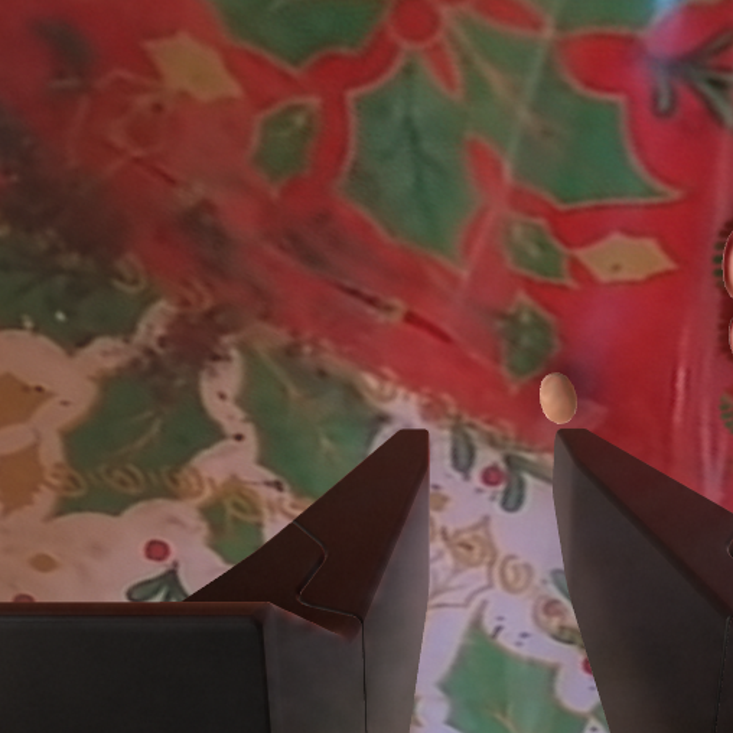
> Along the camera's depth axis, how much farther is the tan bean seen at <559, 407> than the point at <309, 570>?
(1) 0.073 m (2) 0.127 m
(1) 0.073 m
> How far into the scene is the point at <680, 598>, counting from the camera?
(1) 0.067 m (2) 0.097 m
(1) 0.067 m
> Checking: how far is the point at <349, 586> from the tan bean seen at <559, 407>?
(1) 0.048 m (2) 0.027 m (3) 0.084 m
(3) 0.084 m
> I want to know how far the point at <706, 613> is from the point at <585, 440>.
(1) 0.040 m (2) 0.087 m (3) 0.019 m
(1) 0.040 m
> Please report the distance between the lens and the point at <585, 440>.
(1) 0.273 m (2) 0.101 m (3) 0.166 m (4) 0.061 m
(2) 0.101 m
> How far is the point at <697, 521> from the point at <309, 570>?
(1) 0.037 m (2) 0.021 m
(1) 0.037 m
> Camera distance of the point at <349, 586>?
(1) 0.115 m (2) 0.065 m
(2) 0.065 m
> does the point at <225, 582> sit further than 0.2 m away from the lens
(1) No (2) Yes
(1) No
